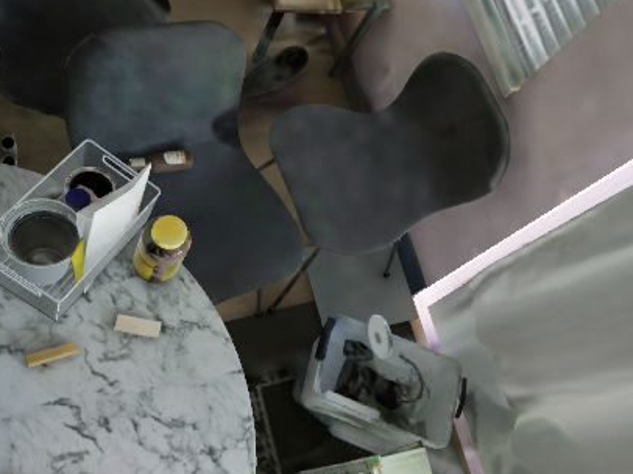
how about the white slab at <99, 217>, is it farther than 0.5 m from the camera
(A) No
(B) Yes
(B)
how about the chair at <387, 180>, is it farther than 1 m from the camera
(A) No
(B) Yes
(B)
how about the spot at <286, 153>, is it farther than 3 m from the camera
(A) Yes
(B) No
(B)
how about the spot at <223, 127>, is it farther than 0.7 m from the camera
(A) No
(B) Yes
(B)
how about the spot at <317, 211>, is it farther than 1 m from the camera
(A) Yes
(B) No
(A)
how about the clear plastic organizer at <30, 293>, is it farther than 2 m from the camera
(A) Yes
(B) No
(B)
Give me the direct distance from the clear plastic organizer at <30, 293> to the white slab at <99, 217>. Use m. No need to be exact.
0.2 m
